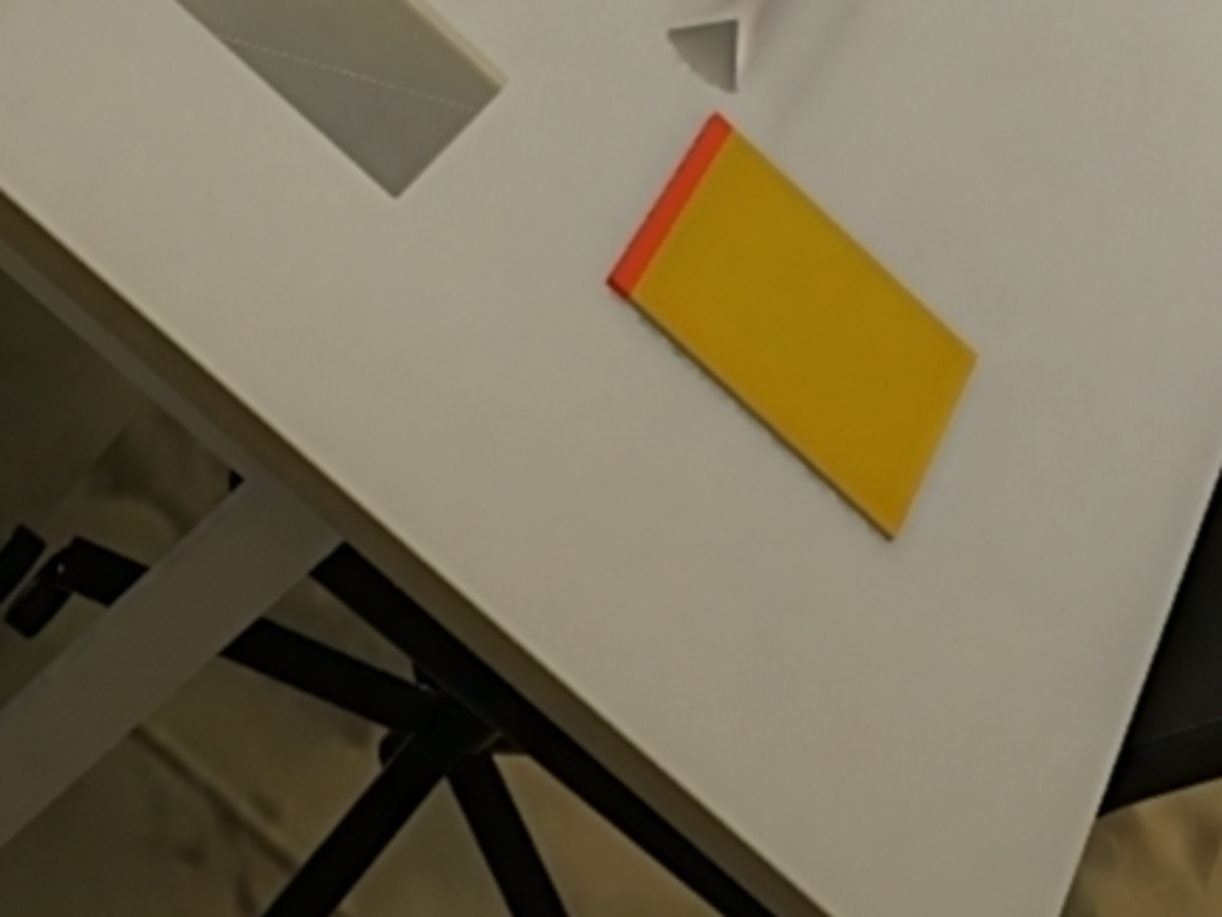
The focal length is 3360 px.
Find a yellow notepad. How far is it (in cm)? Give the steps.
Location: (797, 334)
Opposite edges: (660, 196), (936, 449)
Span in pixels = √((936 - 660)² + (449 - 196)²) = 374 px
Physical span ≈ 21.2 cm
Depth = focal length · physical span / span in pixels = 3360 · 21.2 / 374 = 190.5 cm
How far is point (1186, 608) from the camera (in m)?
2.00
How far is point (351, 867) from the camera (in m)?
2.28
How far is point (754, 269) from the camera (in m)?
1.88
